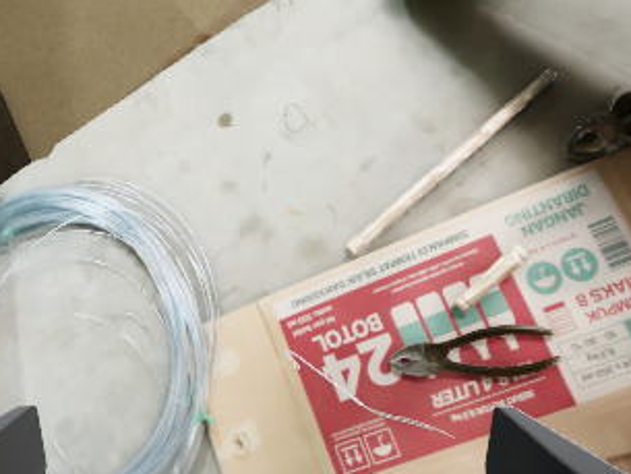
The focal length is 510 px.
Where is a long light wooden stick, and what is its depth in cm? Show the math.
Location: (522, 98)
Edges: (349, 250), (553, 72)
Size in the image = sqrt((553 - 349)^2 + (250 - 72)^2) = 271 px
Real size ≈ 26.9 cm
Depth = focal length * real size / size in the image = 510 * 26.9 / 271 = 50.6 cm
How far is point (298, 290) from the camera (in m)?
0.55
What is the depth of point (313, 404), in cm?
53.3
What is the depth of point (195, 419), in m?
0.56
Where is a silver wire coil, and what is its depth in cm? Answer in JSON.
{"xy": [178, 448], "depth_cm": 55.6}
